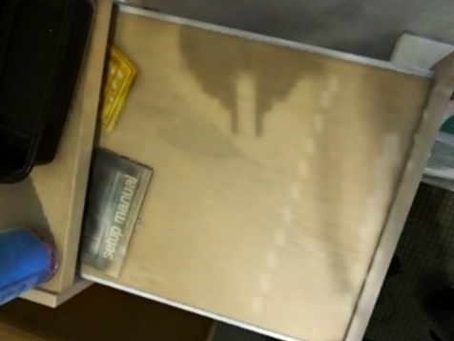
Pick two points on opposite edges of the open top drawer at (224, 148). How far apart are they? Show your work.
Real span ~ 36.4 cm
Edge pixels: (121, 110), (407, 217)
Span in pixels = sqrt((407 - 121)**2 + (217 - 110)**2) = 305 px
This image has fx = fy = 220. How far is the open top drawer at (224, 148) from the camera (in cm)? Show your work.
Depth = focal length * real span / span in pixels = 220 * 36.4 / 305 = 26.3 cm
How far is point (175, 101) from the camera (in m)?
0.262
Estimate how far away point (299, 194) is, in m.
0.261
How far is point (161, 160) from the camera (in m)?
0.273
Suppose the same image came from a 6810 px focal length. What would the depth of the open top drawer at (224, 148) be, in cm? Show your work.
Depth = focal length * real span / span in pixels = 6810 * 36.4 / 305 = 812.7 cm
